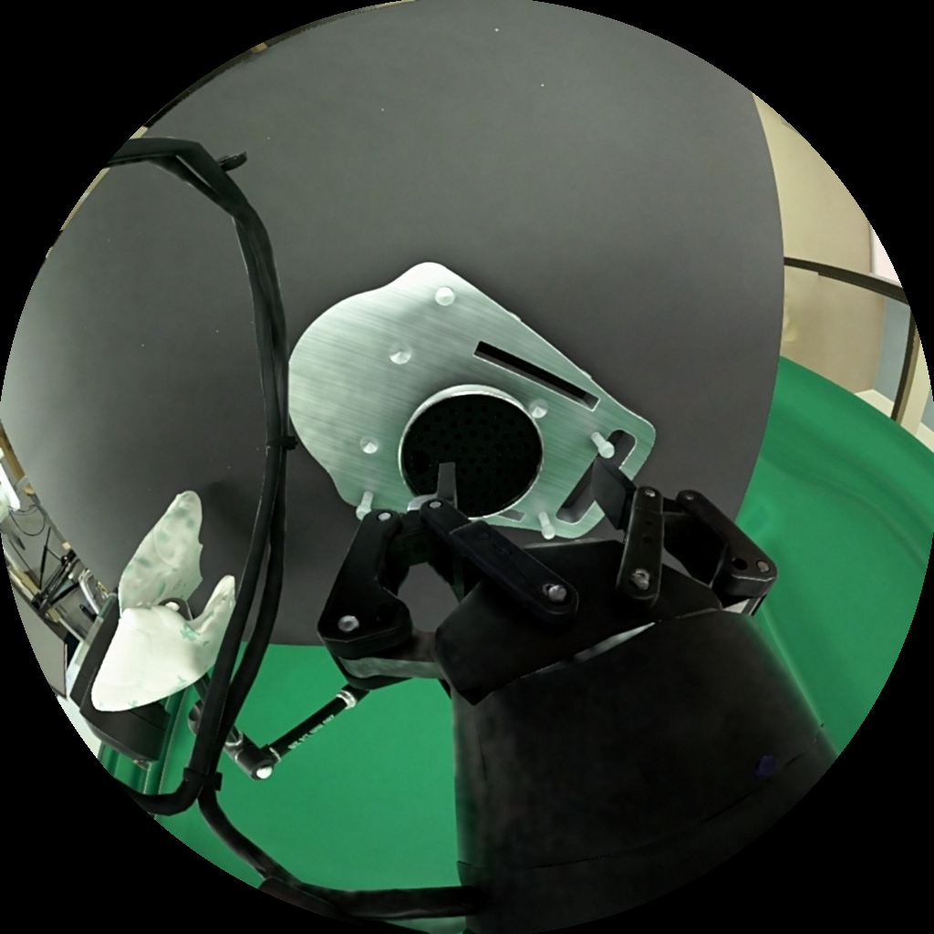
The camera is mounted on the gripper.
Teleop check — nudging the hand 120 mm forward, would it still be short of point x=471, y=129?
no
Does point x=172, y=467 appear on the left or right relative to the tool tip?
Easy: left.
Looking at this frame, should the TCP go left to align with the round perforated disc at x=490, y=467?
yes
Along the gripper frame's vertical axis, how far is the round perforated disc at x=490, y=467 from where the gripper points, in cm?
You'd move 1.1 cm down.
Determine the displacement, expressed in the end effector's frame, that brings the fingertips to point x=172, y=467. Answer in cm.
It's 33.8 cm left, 3.0 cm down and 8.0 cm forward.
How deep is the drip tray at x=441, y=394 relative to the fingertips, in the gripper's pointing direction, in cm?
2.3 cm more.
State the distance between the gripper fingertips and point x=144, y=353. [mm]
Distance is 341 mm.
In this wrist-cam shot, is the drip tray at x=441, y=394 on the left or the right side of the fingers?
Looks like left.
